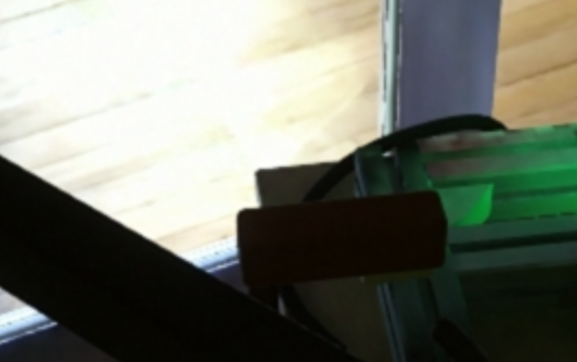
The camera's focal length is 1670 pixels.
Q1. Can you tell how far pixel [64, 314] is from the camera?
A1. 16.2 inches.

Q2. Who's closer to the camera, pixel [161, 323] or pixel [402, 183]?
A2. Pixel [161, 323].

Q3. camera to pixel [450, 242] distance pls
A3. 36.0 inches.

